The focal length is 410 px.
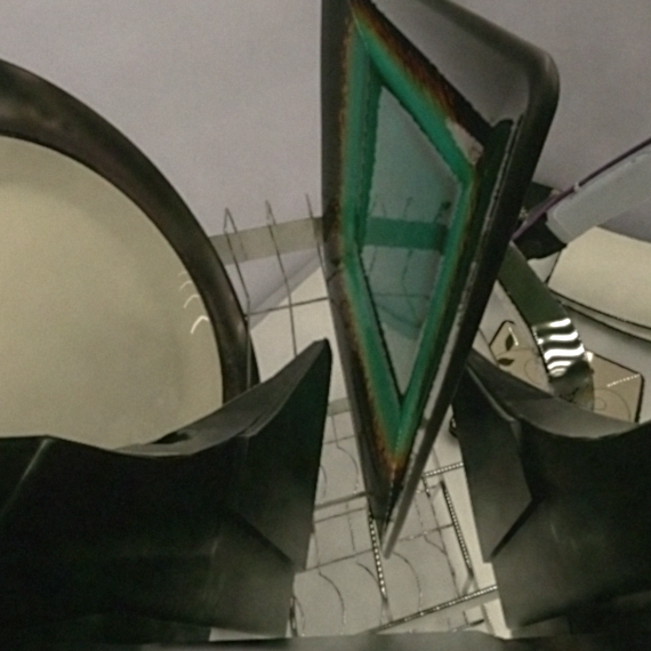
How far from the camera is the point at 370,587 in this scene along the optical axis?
0.492 m

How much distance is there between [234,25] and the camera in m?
0.486

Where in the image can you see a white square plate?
(634, 273)

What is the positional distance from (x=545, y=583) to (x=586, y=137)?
0.906 metres

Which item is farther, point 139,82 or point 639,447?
point 139,82

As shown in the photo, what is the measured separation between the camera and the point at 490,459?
9.0 cm

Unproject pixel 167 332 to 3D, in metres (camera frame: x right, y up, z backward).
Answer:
(-0.086, 0.002, -0.259)

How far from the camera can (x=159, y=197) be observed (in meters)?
0.262

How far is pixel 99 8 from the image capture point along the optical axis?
0.395m

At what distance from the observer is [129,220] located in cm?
24.8

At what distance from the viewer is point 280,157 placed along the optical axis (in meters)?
0.643

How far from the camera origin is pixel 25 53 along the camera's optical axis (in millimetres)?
381

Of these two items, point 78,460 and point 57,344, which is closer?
point 78,460

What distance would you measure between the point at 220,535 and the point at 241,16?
23.72 inches

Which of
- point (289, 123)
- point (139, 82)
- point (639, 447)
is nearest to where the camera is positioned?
point (639, 447)

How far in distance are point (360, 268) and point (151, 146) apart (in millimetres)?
379

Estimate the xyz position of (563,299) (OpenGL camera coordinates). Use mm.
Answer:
(417, 52, -638)

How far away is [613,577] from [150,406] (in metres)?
0.213

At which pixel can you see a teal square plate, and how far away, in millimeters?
(457, 170), 94 millimeters

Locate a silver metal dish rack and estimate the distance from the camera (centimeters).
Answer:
[258,246], 32.7 centimeters
